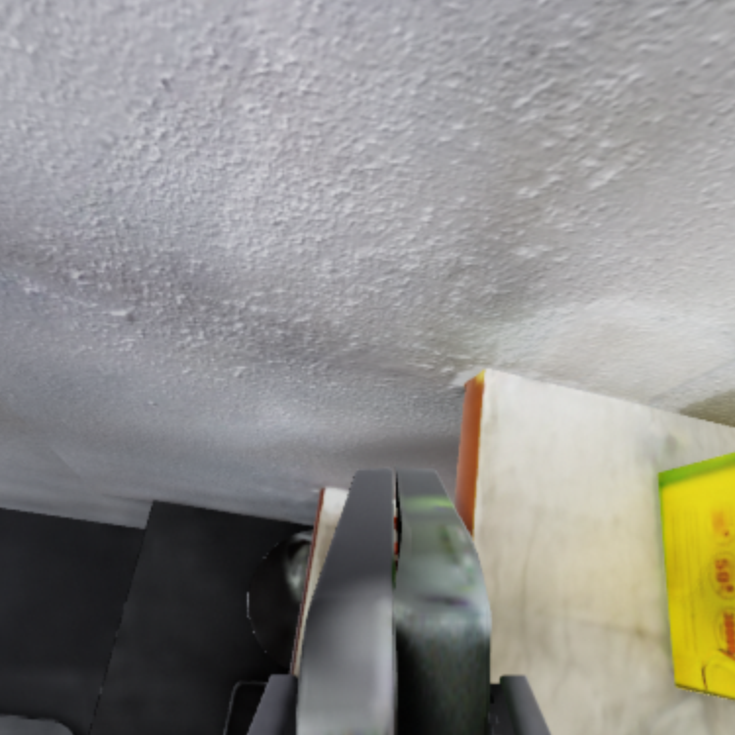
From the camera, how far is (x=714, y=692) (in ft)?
0.826

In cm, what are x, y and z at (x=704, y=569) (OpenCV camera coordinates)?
(16.7, 10.0, 27.2)

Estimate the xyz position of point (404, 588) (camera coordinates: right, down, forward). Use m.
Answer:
(0.007, 0.038, 0.096)

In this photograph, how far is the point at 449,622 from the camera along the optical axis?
88 millimetres

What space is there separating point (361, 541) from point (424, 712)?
0.036 m

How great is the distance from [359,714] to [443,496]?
3.53 inches

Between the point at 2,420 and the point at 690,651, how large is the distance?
611 millimetres

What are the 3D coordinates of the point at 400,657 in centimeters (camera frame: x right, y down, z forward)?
(0.6, 4.5, 8.8)

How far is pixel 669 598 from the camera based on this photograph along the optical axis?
0.960ft

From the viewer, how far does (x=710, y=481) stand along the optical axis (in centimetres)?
28.2

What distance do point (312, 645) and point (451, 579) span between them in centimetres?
2.9

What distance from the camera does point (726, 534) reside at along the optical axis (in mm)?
264

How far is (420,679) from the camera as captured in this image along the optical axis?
0.290 feet

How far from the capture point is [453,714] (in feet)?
0.290

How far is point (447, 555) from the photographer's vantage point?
0.110m

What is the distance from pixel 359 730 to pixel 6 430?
66.7 centimetres

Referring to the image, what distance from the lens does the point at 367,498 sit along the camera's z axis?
0.158 meters

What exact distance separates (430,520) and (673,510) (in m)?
0.229
